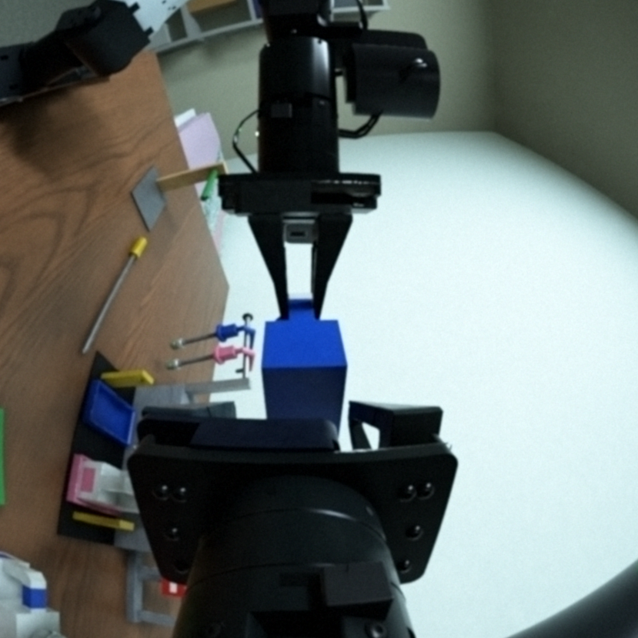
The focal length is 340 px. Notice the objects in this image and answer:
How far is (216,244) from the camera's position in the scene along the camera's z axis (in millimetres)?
1190

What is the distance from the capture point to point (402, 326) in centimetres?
90.7

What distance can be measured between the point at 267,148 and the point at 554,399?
32.25 inches

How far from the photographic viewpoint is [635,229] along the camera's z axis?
3.752 feet

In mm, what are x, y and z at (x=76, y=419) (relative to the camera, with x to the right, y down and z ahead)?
(-291, 125, 323)

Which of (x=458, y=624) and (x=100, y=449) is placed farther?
(x=458, y=624)

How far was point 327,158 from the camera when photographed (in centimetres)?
19.7

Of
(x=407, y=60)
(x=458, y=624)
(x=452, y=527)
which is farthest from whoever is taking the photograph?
(x=452, y=527)

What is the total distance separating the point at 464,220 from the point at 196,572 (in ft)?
4.828

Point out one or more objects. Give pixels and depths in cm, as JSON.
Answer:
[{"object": "metal rod", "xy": [135, 253], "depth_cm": 50.0}, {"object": "white stepped block", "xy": [19, 581], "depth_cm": 13.4}]

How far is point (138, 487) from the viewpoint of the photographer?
86mm

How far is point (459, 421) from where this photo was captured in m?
0.677

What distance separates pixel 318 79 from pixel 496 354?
31.50 inches

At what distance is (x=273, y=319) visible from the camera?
99.4 cm

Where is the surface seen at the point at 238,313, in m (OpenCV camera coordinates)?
(-0.252, -0.017, 1.032)

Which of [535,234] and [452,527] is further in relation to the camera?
[535,234]

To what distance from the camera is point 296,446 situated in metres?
0.094

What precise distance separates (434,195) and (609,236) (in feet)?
2.941
